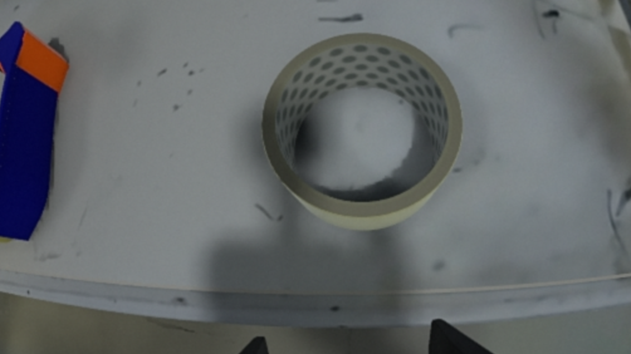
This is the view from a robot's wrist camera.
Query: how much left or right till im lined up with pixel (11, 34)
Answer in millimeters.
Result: 232 left
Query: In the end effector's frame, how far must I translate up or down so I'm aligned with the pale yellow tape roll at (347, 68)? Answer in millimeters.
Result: 72 up
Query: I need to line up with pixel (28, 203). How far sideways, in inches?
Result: 8 left
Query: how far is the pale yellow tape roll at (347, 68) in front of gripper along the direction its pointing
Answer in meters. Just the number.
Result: 0.12
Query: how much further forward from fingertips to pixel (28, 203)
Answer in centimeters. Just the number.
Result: 11
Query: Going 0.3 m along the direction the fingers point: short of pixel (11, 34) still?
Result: no
